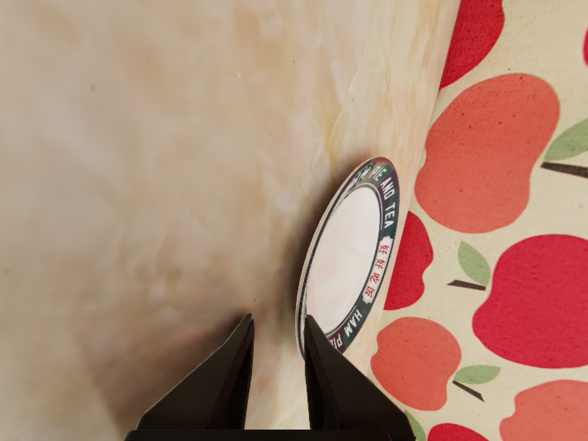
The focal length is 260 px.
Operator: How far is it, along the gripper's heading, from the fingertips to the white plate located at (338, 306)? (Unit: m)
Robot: 0.079 m
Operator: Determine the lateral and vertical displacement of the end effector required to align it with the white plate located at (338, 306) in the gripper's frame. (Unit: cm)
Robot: Right by 5.4 cm / down by 5.6 cm
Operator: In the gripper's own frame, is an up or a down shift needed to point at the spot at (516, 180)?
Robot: Up
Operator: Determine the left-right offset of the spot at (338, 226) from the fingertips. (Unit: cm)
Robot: Right by 4.3 cm
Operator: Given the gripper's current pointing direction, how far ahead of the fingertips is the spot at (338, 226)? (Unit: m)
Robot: 0.069 m
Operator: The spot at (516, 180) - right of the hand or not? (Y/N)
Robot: Y
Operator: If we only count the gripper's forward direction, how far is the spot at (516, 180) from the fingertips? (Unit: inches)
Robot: 8.0 in
